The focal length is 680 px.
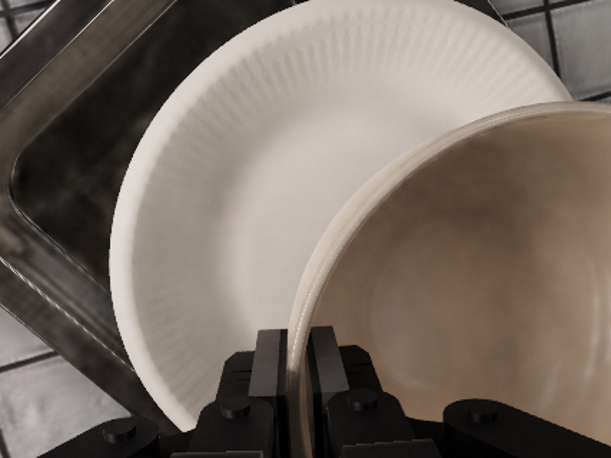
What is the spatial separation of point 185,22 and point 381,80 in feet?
0.226

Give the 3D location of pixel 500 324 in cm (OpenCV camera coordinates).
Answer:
(5.7, 2.8, 19.9)

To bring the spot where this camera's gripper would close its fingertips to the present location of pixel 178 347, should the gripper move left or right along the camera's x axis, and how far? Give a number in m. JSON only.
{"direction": "left", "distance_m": 0.041}

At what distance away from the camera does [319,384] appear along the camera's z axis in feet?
0.404

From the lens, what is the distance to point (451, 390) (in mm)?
198

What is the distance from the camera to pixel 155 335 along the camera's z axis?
22.1 cm

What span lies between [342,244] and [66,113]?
0.439 feet

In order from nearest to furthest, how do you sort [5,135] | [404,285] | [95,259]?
1. [404,285]
2. [5,135]
3. [95,259]

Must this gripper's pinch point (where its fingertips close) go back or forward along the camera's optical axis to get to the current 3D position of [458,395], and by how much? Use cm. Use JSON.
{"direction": "forward", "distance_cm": 4.8}

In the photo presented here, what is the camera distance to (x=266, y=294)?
0.783ft

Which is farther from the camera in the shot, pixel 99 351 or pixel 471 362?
pixel 99 351

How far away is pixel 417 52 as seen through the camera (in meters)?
0.228

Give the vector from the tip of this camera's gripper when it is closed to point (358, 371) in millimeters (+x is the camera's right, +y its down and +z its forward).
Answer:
(12, -5, -14)

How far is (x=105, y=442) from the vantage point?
10.4 cm

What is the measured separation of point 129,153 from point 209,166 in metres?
0.030

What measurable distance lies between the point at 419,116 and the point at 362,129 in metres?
0.022

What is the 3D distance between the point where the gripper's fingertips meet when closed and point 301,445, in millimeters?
19

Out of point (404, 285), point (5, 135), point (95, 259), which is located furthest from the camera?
point (95, 259)

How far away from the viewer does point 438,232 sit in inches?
7.40

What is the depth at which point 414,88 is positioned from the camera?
0.236 m

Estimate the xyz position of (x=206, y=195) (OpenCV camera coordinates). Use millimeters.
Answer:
(-33, -11, 224)

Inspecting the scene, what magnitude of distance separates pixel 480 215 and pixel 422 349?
42mm

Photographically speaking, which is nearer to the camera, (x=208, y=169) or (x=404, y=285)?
(x=404, y=285)

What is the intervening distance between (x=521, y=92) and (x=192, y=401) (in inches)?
6.11

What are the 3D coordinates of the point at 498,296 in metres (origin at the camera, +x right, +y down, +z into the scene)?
(0.056, 0.020, 0.198)

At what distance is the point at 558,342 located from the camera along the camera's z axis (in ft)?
0.653

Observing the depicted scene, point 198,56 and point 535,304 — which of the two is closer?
point 535,304
